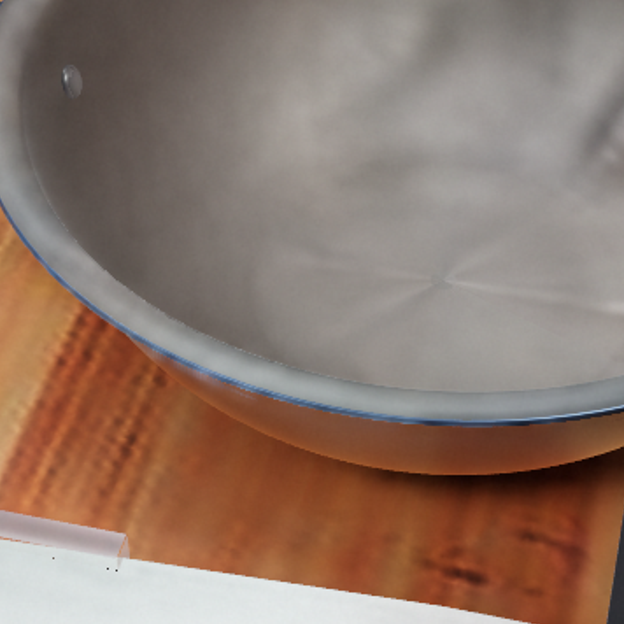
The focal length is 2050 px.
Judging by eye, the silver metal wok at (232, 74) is 24.2 cm from the camera.
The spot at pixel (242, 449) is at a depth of 21.4 cm.
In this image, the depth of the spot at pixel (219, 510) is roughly 20.8 cm.
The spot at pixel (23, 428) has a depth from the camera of 21.6 cm.
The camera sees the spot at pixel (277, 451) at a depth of 21.4 cm.
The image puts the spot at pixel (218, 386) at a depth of 19.0 cm.
